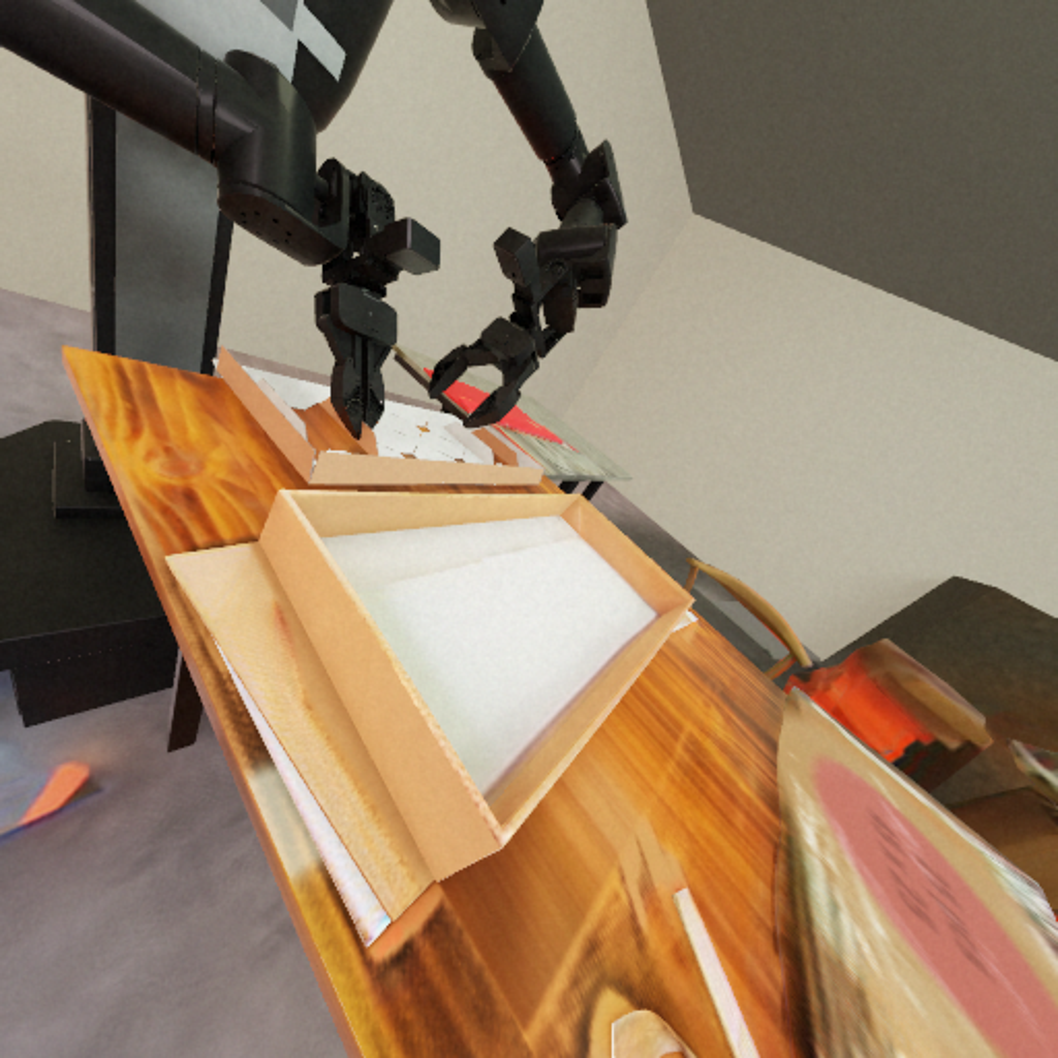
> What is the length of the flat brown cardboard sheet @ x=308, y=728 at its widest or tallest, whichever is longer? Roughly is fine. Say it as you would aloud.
Ten inches.
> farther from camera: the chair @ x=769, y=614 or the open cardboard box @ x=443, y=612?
The chair.
